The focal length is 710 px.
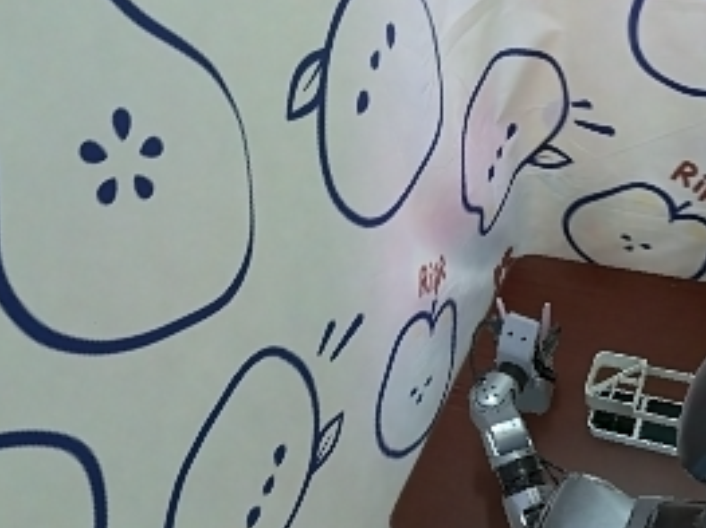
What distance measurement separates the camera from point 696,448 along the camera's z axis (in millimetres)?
443

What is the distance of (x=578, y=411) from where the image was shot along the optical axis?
1060mm

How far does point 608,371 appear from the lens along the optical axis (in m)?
1.092

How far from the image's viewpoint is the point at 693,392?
474 mm

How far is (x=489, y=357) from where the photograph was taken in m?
1.186

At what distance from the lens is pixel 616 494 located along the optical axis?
0.613 m

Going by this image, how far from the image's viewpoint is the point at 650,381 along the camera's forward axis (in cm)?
105.3
